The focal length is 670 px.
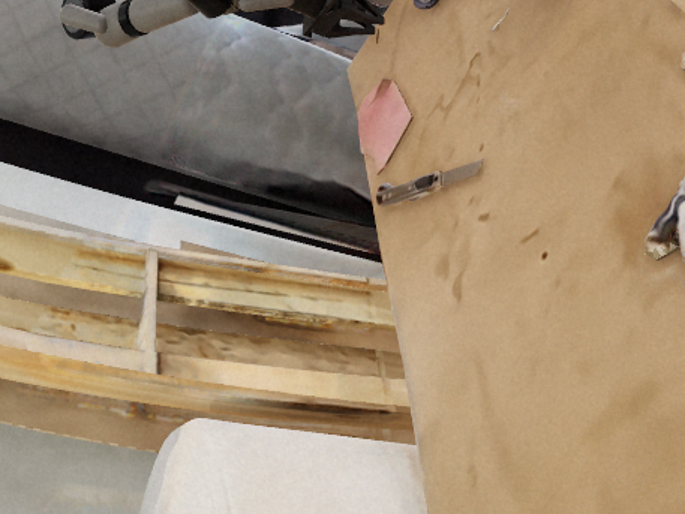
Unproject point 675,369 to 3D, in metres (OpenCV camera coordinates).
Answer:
(0.241, 0.085, 0.442)

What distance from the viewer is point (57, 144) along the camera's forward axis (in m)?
1.753

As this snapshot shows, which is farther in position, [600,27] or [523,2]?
[523,2]

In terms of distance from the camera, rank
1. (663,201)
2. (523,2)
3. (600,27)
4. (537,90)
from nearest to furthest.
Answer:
(663,201), (600,27), (537,90), (523,2)

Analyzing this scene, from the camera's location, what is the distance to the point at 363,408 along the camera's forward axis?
1068 mm

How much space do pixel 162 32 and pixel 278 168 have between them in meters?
0.475

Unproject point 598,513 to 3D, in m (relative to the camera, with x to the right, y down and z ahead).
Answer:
(0.197, 0.200, 0.468)

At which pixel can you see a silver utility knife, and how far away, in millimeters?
[430, 180], 774 millimeters

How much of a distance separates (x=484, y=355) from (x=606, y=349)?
0.497 ft

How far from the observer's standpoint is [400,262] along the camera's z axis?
815mm

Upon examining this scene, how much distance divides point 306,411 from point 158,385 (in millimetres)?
245

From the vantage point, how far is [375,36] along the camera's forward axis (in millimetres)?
1037

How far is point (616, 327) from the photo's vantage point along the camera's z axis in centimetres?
50.2

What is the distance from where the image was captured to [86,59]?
1.465 meters

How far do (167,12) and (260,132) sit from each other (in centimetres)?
77.9

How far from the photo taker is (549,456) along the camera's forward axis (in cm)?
53.0

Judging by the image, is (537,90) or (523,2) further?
(523,2)

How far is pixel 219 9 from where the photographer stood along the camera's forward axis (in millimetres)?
886
